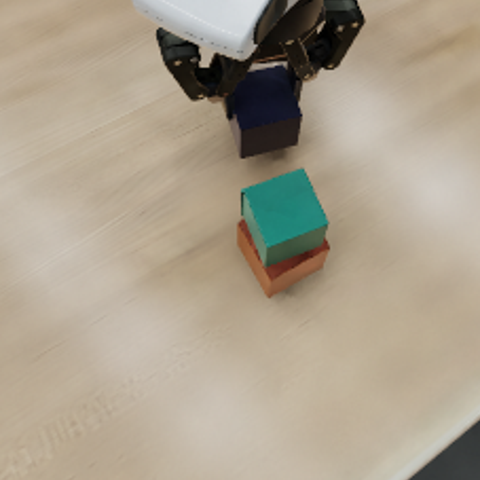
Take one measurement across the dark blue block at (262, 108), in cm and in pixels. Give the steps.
Actual size ≈ 6.6 cm
Endpoints: (253, 70), (273, 149)
Size in the image = √((273 − 253)² + (149 − 70)²) = 81 px
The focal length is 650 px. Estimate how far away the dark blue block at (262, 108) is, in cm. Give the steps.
Depth = focal length × actual size / size in the image = 650 × 6.6 / 81 = 53.0 cm
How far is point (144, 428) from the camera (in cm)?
44.5
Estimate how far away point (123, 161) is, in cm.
53.2
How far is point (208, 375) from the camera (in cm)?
46.6
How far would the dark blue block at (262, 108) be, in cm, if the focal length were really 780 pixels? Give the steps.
Depth = focal length × actual size / size in the image = 780 × 6.6 / 81 = 63.6 cm
